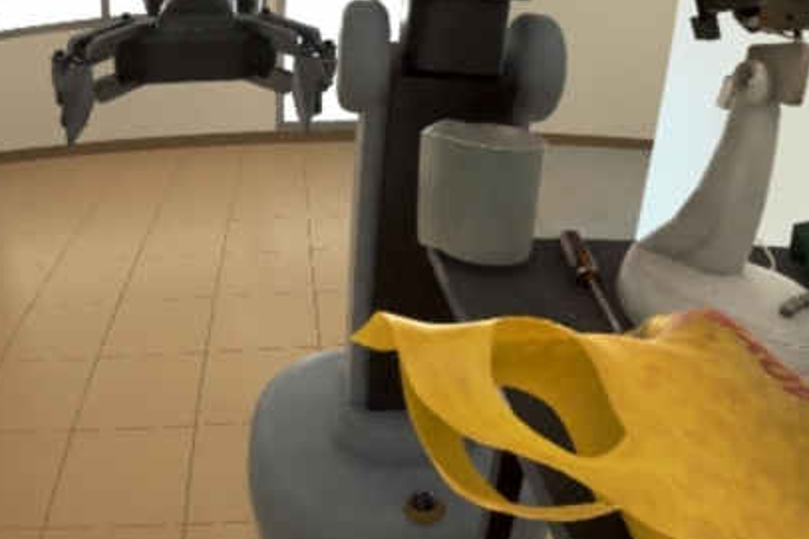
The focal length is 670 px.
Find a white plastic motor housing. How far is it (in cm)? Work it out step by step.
Position in the image: (456, 181)
Endpoints: (419, 184), (538, 201)
Apparent size = sqrt((538 - 419)**2 + (201 - 184)**2) = 120 px
Actual size ~ 11.0 cm
Depth = focal length * actual size / apparent size = 670 * 11.0 / 120 = 61.4 cm
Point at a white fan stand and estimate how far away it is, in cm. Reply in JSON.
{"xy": [798, 333], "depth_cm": 49.7}
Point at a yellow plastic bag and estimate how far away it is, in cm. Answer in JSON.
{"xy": [754, 494], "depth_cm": 22.5}
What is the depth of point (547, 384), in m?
0.256
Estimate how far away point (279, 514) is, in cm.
99.4
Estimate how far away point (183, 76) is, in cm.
31.5
